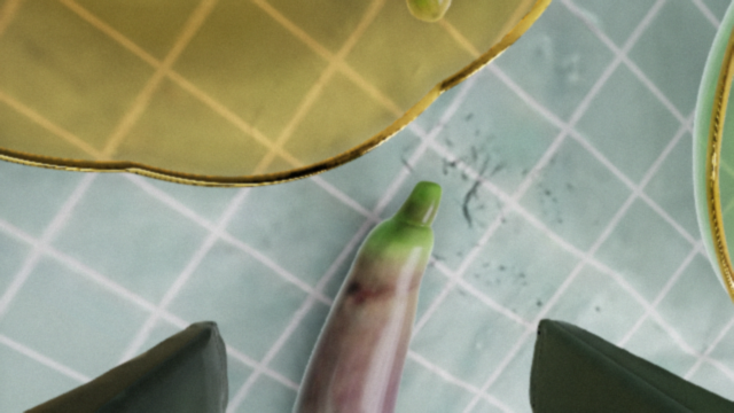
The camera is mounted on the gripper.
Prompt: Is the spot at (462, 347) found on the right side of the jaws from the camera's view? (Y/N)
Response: Y.

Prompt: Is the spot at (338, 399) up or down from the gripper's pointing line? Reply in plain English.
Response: In the tool frame, the vertical direction toward the spot at (338, 399) is down.

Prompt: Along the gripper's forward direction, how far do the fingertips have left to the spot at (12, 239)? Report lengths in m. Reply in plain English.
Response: Along the tool axis, the spot at (12, 239) sits beyond the tool tip by 0.054 metres.

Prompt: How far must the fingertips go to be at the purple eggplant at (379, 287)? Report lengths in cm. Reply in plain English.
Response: The gap from the gripper tips to the purple eggplant at (379, 287) is around 4.1 centimetres.

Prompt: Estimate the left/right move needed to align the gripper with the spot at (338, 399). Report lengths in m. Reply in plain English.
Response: Centering the tool tip on the spot at (338, 399) calls for a sideways translation of 0.013 metres left.

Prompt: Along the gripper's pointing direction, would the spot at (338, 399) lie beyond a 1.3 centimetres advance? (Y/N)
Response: Y.

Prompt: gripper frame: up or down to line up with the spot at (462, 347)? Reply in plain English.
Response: In the gripper's own frame, the vertical direction toward the spot at (462, 347) is down.

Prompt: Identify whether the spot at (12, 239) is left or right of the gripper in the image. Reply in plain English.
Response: In this image, the spot at (12, 239) sits on the gripper's left.

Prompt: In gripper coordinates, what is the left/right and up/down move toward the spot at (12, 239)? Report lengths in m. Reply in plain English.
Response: The alignment correction needed for the spot at (12, 239) in the gripper frame is 0.133 metres left and 0.010 metres up.

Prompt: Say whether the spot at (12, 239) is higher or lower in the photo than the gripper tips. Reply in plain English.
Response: The spot at (12, 239) is higher in the photo.

